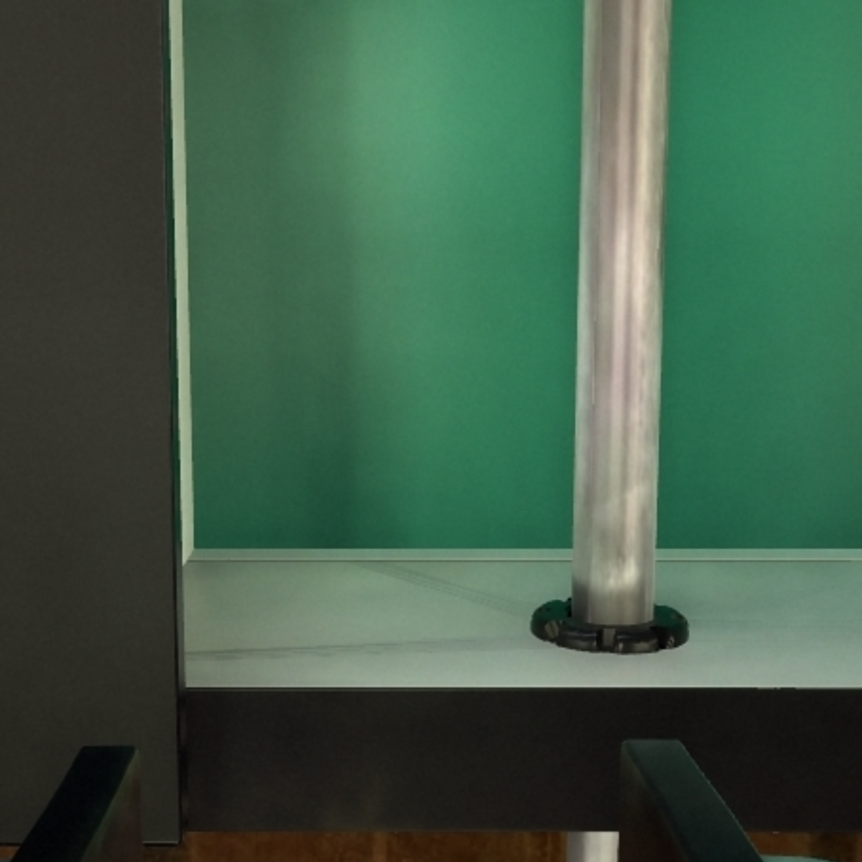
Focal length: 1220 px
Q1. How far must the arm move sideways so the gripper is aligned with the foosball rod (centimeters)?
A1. 4.5 to the right

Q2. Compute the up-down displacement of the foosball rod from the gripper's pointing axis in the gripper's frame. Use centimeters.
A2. 6.9 up

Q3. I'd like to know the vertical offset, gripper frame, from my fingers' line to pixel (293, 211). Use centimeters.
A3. 8.5 up

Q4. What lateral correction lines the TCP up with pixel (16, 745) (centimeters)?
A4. 6.0 to the left

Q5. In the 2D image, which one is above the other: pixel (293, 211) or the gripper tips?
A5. pixel (293, 211)

